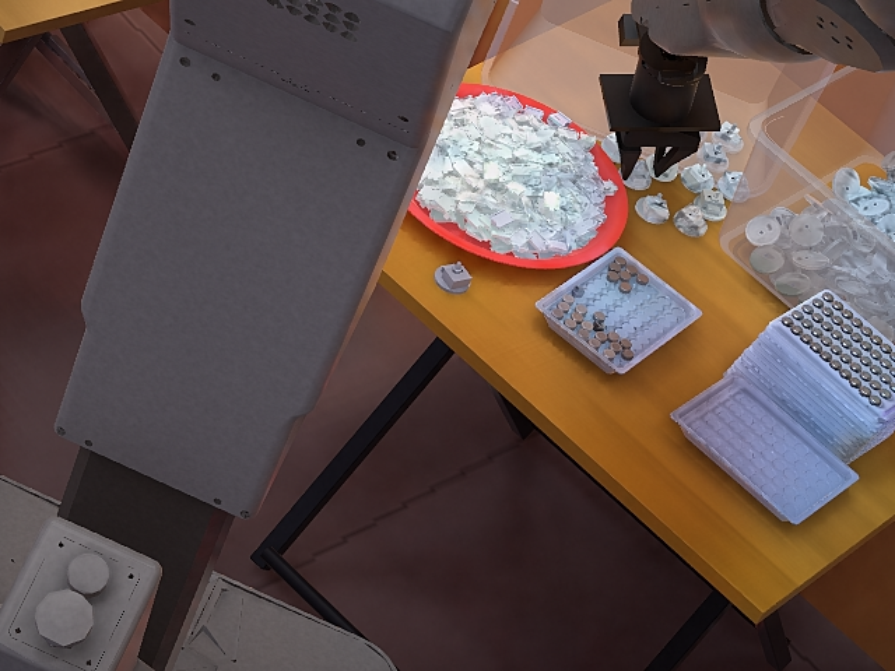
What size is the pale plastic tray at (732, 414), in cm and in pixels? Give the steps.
Actual size ~ 14.3 cm
Edges: (700, 394), (826, 503)
Size in pixels = sqrt((826 - 700)**2 + (503 - 394)**2) = 167 px
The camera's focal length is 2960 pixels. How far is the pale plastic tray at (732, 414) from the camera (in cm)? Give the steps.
Distance from the camera = focal length * actual size / size in pixels = 2960 * 14.3 / 167 = 253.5 cm
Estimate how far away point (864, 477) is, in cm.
256.7
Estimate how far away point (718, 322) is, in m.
2.651
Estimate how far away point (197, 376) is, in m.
2.126
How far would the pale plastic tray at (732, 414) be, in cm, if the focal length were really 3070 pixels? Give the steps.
Distance from the camera = focal length * actual size / size in pixels = 3070 * 14.3 / 167 = 262.9 cm
